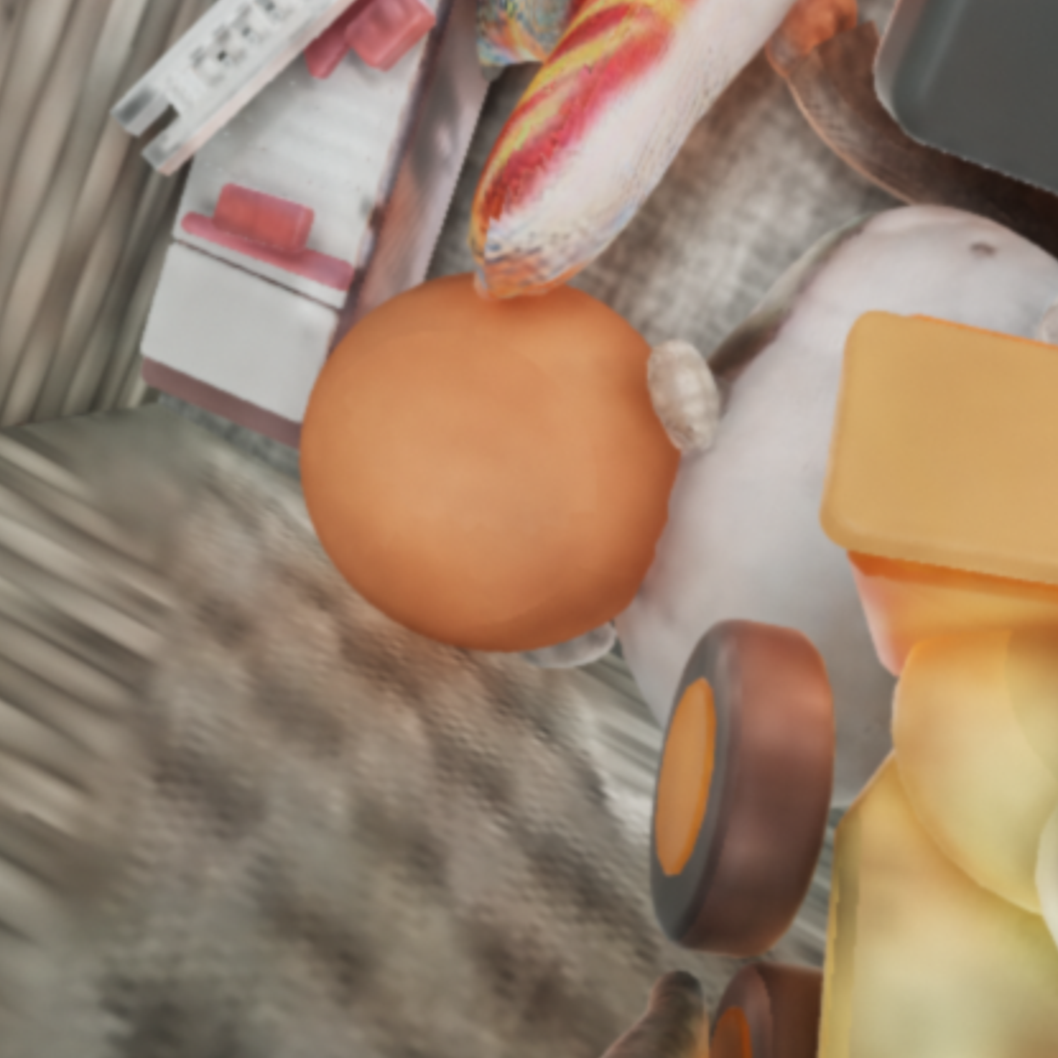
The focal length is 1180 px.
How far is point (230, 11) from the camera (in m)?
0.23
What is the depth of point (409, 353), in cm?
22.5
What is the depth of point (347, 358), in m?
0.23
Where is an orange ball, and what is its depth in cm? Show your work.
Position in the image: (554, 495)
Endpoints: (301, 430), (670, 492)
Size in the image = √((670 - 301)² + (492 - 430)²) = 374 px
Real size ≈ 7.4 cm
Distance = focal length × real size / size in the image = 1180 × 7.4 / 374 = 23.3 cm
